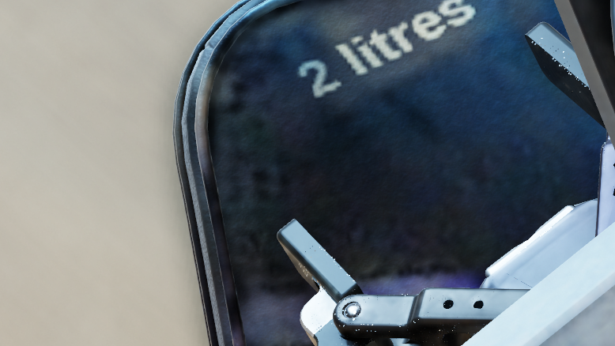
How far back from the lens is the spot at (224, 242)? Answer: ~921mm.
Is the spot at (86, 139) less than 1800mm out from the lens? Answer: Yep.
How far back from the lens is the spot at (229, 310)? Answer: ~918mm.
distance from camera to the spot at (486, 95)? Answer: ~927mm.
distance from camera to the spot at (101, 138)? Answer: ~971mm.
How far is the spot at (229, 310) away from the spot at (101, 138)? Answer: ~86mm.
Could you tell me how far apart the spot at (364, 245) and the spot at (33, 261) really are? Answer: ~112mm.
